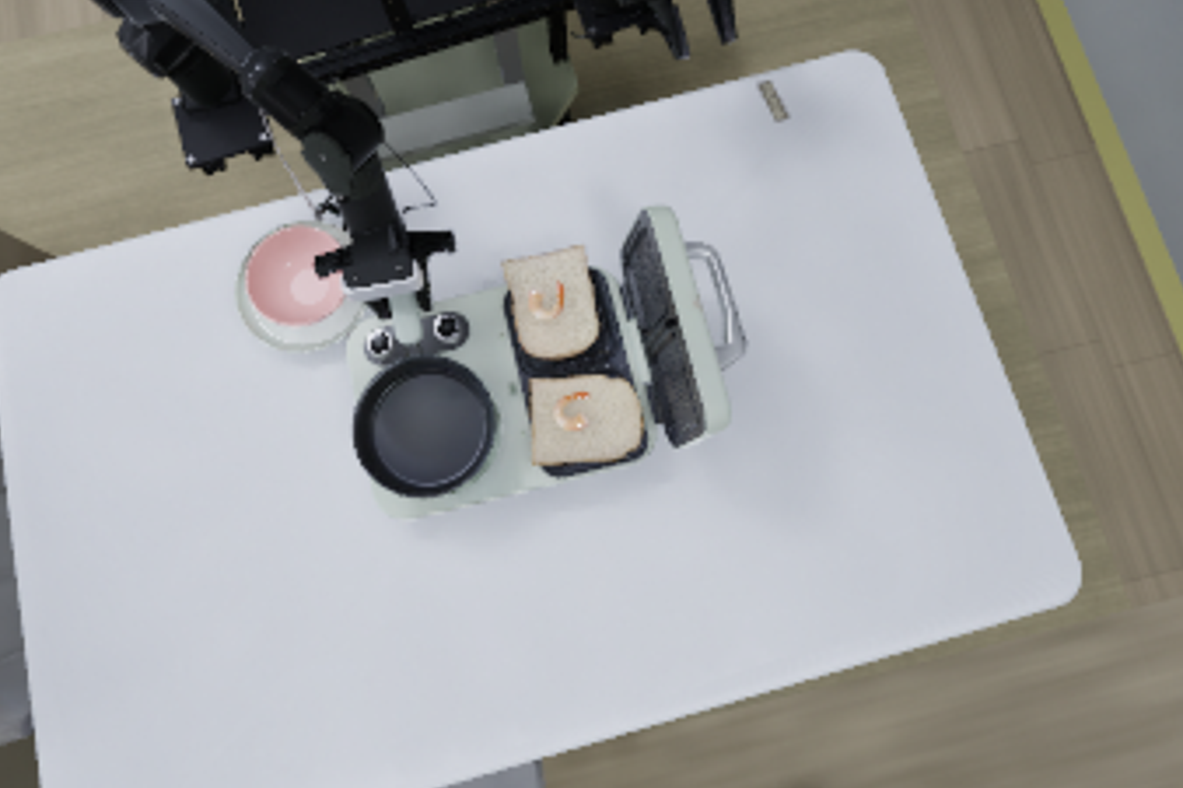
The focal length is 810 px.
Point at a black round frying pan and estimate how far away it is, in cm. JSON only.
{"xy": [442, 443], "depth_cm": 94.4}
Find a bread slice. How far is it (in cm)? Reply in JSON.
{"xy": [533, 334], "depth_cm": 98.6}
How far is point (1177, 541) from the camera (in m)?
1.703
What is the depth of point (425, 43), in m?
1.200
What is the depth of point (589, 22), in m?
1.158
